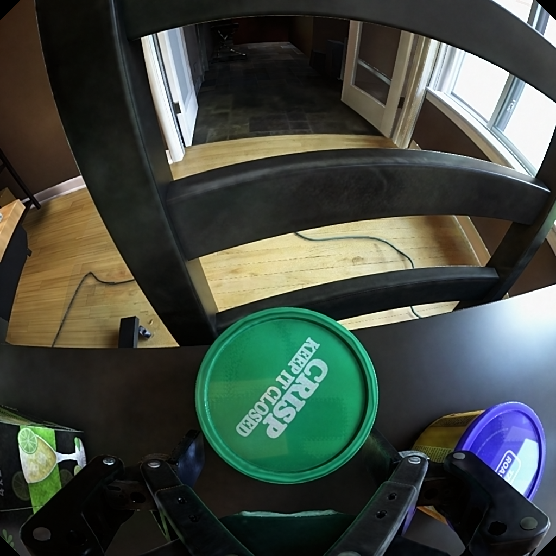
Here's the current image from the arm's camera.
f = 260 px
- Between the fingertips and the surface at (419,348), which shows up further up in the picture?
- the surface at (419,348)
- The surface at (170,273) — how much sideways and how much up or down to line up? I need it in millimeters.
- left by 68 millimetres, up by 96 millimetres
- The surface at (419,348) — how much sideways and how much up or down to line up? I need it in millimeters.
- right by 111 millimetres, up by 42 millimetres
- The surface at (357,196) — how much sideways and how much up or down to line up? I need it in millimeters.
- right by 47 millimetres, up by 145 millimetres
